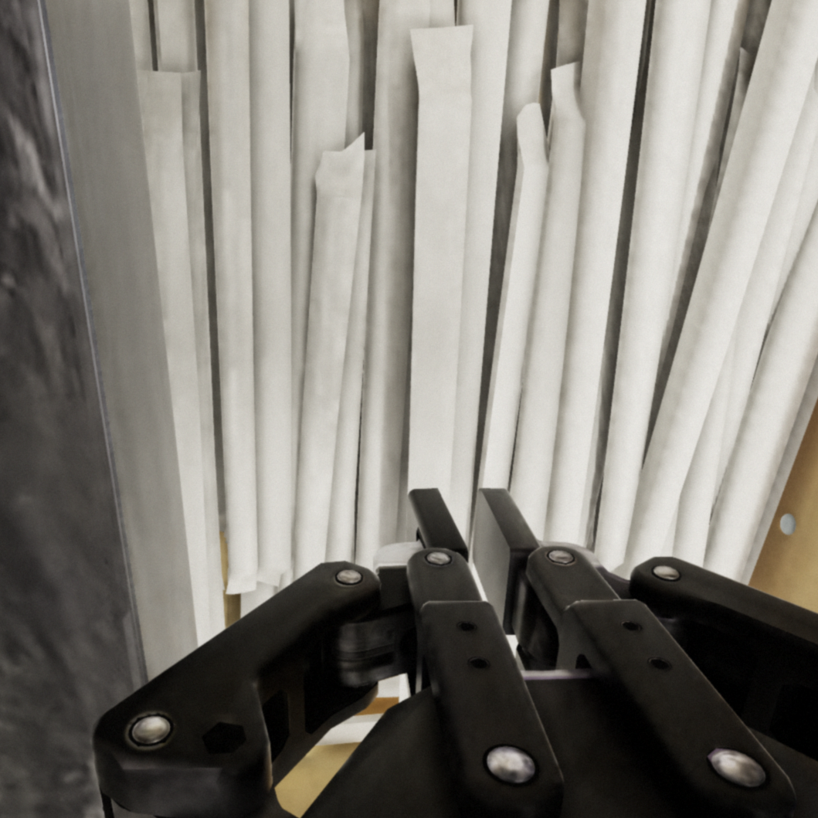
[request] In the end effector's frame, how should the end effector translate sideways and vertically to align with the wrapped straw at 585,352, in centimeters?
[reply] 4.7 centimeters to the right; 3.6 centimeters up
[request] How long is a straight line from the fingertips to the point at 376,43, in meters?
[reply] approximately 0.147 meters
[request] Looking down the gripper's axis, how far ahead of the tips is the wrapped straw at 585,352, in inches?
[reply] approximately 1.9 inches
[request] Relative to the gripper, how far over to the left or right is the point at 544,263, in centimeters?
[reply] 3.4 centimeters to the right
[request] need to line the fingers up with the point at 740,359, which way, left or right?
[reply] right
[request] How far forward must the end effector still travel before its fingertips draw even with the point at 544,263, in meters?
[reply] approximately 0.056 meters
